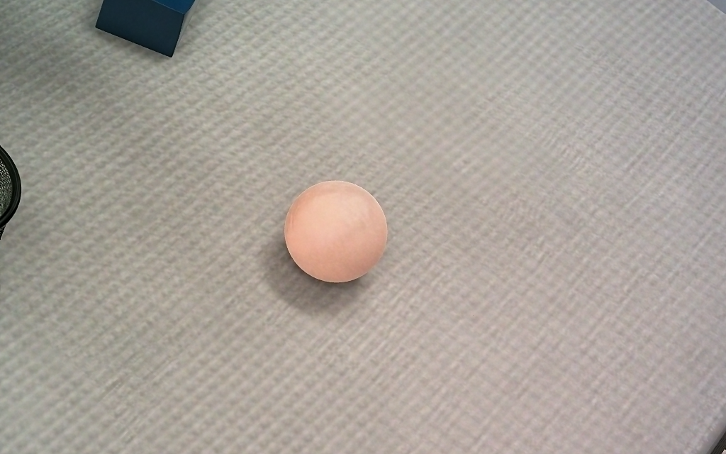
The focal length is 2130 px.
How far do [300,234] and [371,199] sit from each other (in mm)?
49

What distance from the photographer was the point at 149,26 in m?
1.365

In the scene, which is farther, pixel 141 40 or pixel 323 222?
pixel 141 40

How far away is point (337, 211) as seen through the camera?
125.8 centimetres

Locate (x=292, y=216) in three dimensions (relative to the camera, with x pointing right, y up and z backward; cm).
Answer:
(-4.2, 0.6, -127.1)

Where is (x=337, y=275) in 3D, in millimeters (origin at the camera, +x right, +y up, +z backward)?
(-15, -29, -1269)

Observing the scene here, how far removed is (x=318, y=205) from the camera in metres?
1.262

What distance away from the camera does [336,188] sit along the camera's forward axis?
1270mm

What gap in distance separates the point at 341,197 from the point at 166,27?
0.186 meters

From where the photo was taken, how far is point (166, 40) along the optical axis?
1.369 m

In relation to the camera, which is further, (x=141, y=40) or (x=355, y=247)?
(x=141, y=40)

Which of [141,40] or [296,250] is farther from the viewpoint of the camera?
[141,40]

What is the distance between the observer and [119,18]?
1.366m

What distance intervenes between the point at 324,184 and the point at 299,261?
1.90 inches

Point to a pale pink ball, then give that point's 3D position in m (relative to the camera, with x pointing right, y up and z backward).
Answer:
[338,228], at (-0.014, -0.001, -1.255)

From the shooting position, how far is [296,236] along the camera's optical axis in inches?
49.83

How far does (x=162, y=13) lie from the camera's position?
135.5cm
